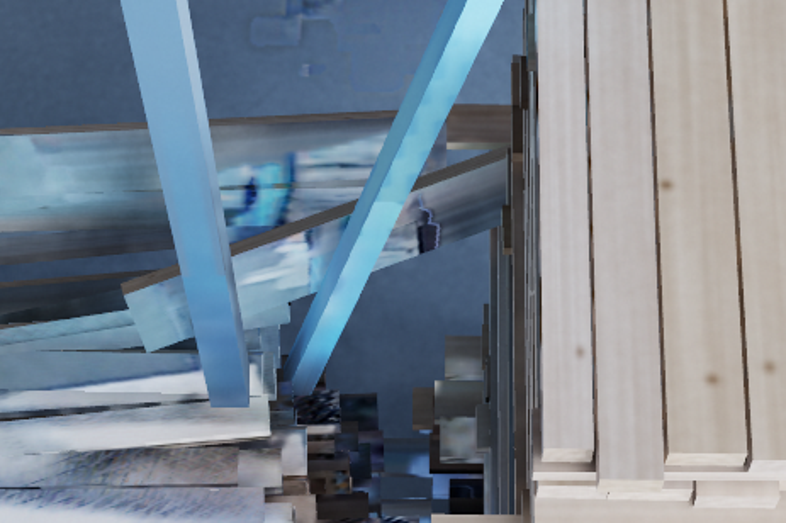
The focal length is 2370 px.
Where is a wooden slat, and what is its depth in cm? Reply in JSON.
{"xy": [618, 415], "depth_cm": 188.8}
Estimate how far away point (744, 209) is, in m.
1.969
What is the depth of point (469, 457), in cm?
280.1
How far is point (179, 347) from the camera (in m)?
2.696
